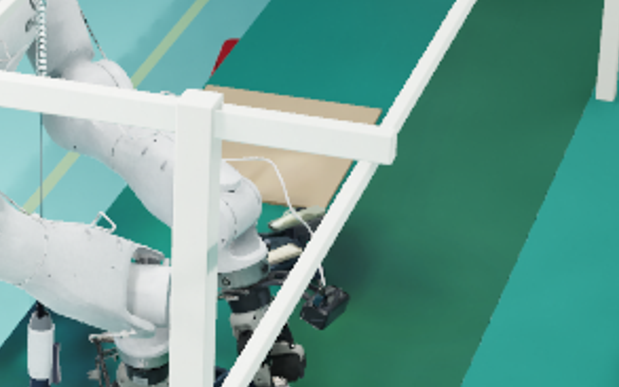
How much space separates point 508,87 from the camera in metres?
4.770

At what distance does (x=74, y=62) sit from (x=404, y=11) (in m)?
1.327

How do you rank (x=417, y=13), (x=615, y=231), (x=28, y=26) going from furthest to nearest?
(x=417, y=13) → (x=615, y=231) → (x=28, y=26)

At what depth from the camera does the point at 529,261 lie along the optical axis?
13.714ft

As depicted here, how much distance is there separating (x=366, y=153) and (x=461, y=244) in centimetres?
209.0

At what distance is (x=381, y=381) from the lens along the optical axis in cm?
383.1

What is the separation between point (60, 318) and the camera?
3954 millimetres

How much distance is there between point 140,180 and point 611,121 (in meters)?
1.187

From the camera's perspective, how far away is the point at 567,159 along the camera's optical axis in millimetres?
4514

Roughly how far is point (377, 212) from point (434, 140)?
293 millimetres

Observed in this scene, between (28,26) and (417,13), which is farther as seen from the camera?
(417,13)

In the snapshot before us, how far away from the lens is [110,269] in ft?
11.033

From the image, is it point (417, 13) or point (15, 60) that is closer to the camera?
point (15, 60)

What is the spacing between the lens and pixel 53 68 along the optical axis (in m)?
3.833

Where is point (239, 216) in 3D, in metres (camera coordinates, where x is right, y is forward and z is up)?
(-0.090, 3.625, -0.030)

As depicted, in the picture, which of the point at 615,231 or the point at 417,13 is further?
the point at 417,13

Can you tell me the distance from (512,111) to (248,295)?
1134 millimetres

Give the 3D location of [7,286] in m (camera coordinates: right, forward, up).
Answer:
(-0.595, 5.547, -0.183)

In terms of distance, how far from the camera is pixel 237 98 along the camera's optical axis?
15.297 ft

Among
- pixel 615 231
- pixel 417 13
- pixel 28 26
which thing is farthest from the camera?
pixel 417 13

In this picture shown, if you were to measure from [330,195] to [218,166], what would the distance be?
7.035 ft

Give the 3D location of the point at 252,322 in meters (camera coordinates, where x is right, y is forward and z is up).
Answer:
(-0.074, 3.661, -0.167)

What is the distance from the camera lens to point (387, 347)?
12.856 feet
